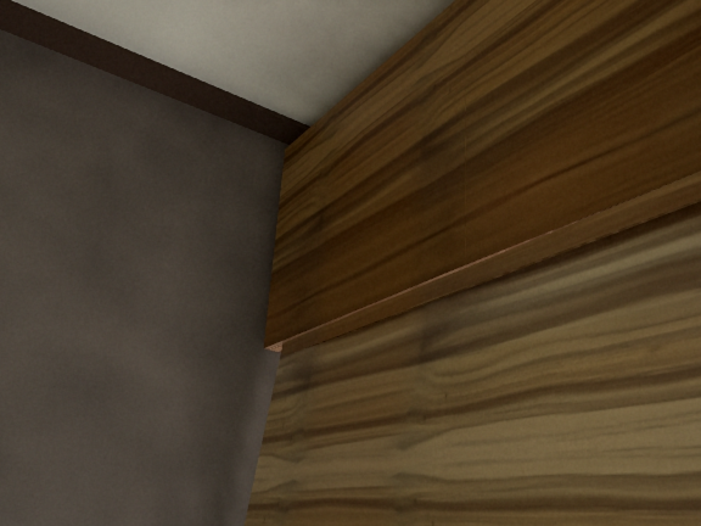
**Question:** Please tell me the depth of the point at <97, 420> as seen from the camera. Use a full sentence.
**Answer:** The camera sees the point at <97, 420> at a depth of 1.32 m.

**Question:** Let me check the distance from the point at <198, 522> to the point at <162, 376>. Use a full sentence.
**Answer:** The distance of the point at <198, 522> from the point at <162, 376> is about 0.29 m.

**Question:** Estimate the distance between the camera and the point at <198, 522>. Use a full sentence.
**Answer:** The estimated depth of the point at <198, 522> from the camera is 1.37 m.

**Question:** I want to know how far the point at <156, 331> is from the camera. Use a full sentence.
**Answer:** The distance from the camera to the point at <156, 331> is 1.43 m.

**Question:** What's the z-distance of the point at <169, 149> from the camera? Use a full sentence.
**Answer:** The distance between the lens and the point at <169, 149> is 1.56 m.

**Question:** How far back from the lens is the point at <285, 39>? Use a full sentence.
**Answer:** The range from the camera to the point at <285, 39> is 1.40 m.

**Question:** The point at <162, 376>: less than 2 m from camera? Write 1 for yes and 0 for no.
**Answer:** 1

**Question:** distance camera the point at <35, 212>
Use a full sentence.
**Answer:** In camera coordinates, the point at <35, 212> has a depth of 1.37 m.

